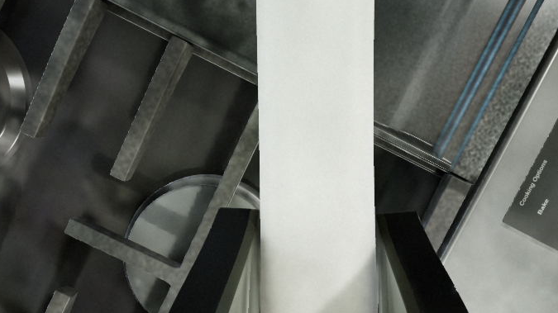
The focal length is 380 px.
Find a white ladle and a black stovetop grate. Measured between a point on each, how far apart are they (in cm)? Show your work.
White ladle: at (311, 68), depth ≈ 5.7 cm
Black stovetop grate: at (48, 100), depth ≈ 22.3 cm
Gap in the image plane ≈ 15.8 cm
Depth gap = 22.3 - 5.7 = 16.6 cm
Total distance = √(gap in the image plane² + depth gap²) = √(15.8² + 16.6²) = 22.9 cm
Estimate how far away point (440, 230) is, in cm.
22.9
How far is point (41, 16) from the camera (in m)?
0.270
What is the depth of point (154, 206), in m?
0.264
